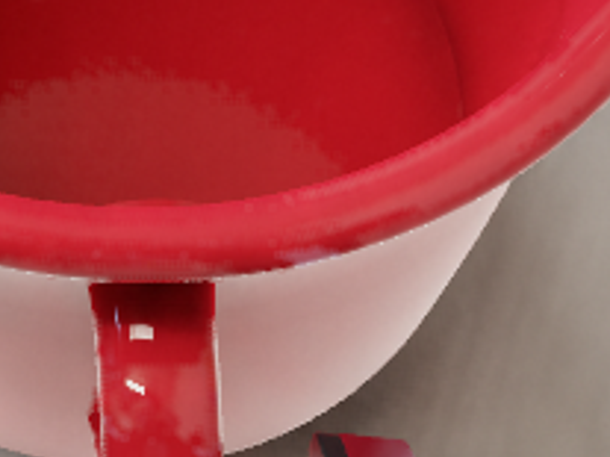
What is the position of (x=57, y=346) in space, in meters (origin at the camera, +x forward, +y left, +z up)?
(0.152, 0.020, -0.009)

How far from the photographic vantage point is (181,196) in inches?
8.08

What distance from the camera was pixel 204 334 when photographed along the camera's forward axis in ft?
0.433

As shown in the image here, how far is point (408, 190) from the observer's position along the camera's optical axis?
12.4 centimetres

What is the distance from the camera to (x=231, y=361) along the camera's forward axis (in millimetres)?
159

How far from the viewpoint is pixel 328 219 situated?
0.404ft

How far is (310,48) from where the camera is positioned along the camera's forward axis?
0.213m

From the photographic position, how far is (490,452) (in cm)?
20.3

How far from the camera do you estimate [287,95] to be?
21.1 cm

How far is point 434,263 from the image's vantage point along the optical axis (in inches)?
6.42
